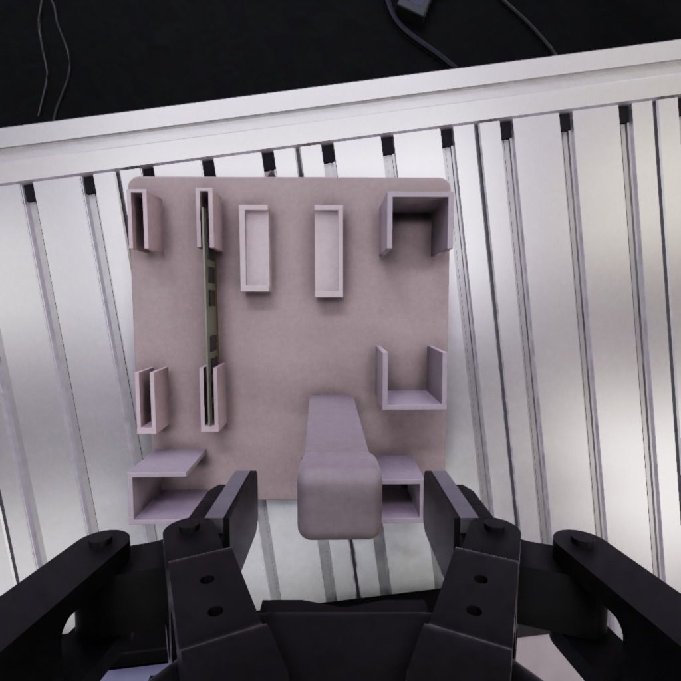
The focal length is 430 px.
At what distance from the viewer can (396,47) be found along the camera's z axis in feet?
3.35

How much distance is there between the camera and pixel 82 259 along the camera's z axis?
290mm

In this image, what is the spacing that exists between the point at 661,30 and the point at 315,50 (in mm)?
823

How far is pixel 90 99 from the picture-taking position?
1020mm

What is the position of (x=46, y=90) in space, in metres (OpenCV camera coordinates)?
(-0.690, -0.588, 1.017)

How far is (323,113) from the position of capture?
28.8cm

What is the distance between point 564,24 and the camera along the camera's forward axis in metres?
1.02

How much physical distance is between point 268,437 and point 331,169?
0.19 m

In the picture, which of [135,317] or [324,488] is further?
[135,317]

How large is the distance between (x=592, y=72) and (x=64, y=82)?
1175 millimetres

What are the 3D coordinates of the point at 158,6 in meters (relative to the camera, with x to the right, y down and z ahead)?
(-0.423, -0.776, 1.005)

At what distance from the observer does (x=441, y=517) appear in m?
0.13

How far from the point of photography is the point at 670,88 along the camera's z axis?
287 millimetres

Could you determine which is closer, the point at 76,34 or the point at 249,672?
the point at 249,672

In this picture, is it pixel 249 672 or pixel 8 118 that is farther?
pixel 8 118

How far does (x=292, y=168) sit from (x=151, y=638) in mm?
333

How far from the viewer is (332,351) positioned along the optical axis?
291mm
